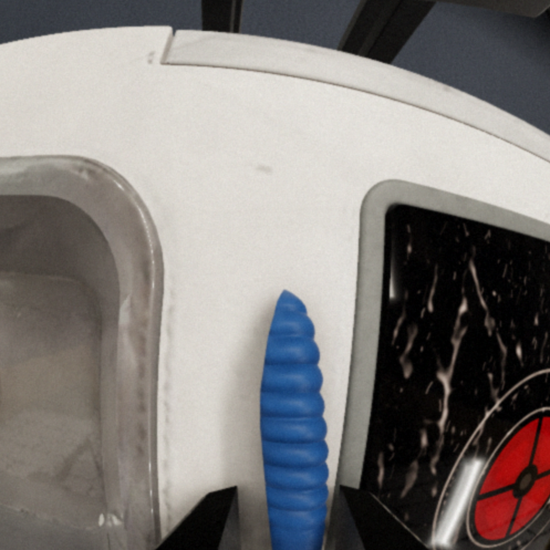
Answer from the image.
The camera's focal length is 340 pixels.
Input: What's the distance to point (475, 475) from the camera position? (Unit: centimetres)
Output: 8.8cm, roughly.
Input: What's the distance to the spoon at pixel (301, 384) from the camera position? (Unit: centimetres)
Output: 6.6cm, roughly.
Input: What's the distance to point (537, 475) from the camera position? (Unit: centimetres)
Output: 9.3cm, roughly.
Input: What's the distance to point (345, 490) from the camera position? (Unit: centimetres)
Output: 7.4cm, roughly.
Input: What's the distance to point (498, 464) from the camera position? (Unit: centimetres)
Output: 9.0cm, roughly.
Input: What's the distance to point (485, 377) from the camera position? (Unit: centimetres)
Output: 9.1cm, roughly.
